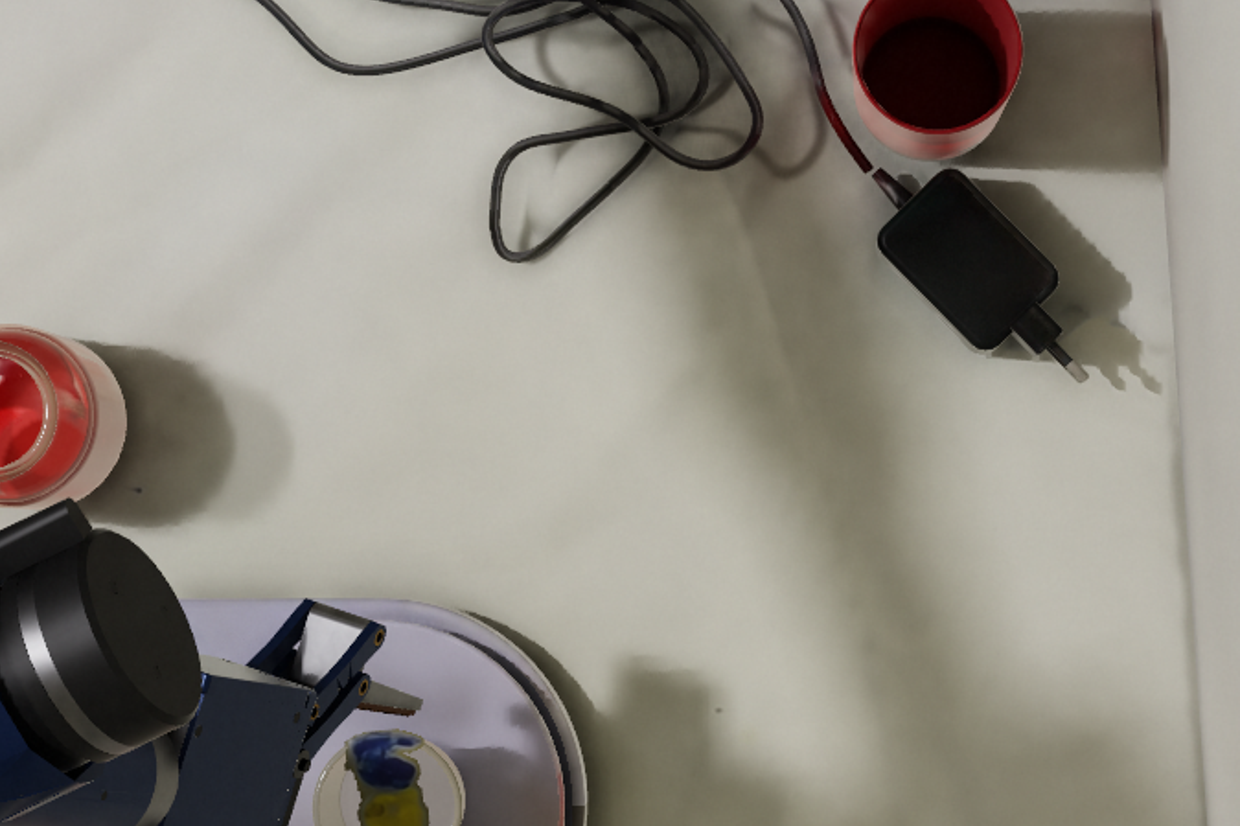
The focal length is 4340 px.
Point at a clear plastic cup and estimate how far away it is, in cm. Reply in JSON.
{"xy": [405, 810], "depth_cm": 160.8}
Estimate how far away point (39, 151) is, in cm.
172.4
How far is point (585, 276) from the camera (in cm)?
170.7
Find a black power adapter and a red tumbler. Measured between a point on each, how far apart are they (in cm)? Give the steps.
Black power adapter: at (996, 271), depth ≈ 165.2 cm
Red tumbler: at (930, 61), depth ≈ 169.7 cm
Offset across the image ≈ 8.6 cm
Depth offset = 169.7 - 165.2 = 4.5 cm
Distance = √(offset across the image² + depth offset²) = √(8.6² + 4.5²) = 9.7 cm
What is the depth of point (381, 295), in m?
1.712
